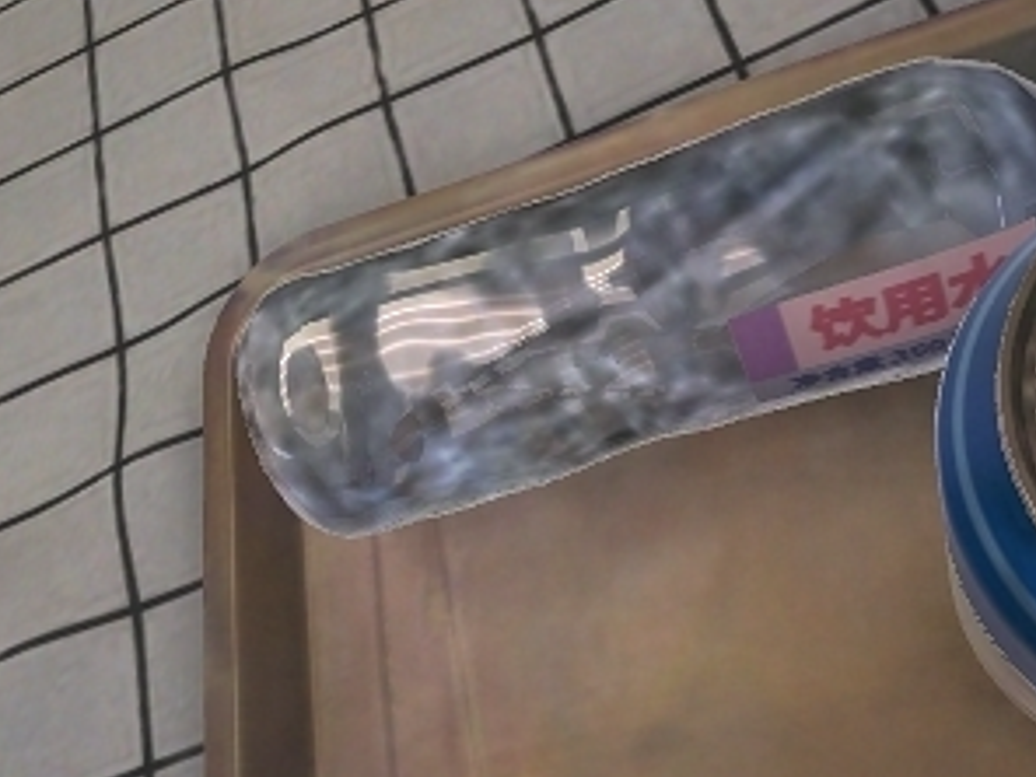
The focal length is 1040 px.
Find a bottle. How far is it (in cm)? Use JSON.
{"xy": [901, 159], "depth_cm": 17.3}
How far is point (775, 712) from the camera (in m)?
0.20
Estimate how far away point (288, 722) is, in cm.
22.4
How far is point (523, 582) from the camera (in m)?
0.22
